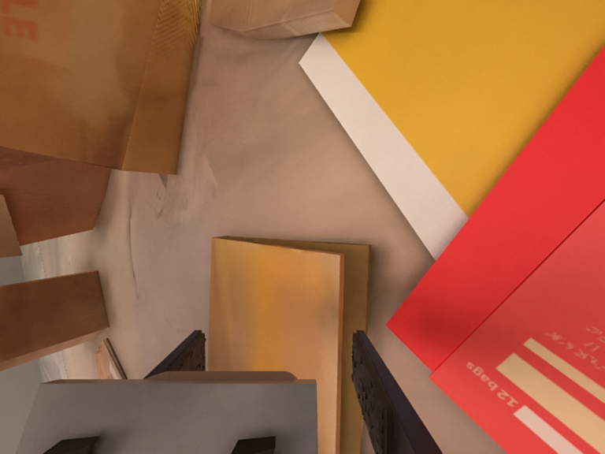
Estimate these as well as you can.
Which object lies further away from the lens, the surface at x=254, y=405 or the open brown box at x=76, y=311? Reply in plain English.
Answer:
The open brown box at x=76, y=311 is further.
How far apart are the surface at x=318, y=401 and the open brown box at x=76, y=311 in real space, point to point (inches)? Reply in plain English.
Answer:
32.8 inches or so.
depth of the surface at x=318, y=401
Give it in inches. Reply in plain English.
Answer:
Its depth is about 7.5 inches.
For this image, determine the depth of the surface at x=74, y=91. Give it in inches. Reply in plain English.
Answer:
The depth is 11.8 inches.
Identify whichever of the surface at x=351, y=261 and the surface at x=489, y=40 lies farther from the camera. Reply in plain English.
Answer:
Probably the surface at x=351, y=261.
